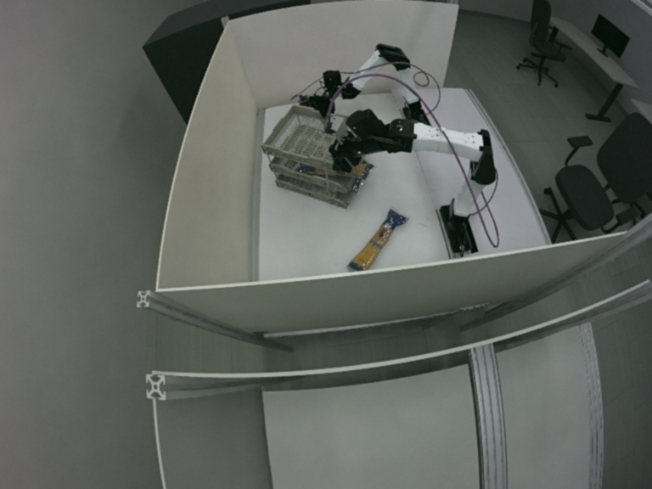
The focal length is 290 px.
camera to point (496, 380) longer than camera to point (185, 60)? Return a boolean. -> false
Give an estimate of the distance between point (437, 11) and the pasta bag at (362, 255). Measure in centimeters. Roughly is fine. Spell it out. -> one hundred nineteen centimetres
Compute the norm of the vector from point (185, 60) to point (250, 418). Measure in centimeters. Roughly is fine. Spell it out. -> one hundred sixty-seven centimetres
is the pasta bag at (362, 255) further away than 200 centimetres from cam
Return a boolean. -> false
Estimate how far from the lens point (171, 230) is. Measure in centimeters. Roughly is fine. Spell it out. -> fifty-four centimetres
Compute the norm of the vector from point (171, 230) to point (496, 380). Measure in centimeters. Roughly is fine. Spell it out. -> one hundred seven centimetres
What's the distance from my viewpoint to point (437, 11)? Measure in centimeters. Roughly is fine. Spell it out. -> ninety-five centimetres
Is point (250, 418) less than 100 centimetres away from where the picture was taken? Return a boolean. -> true
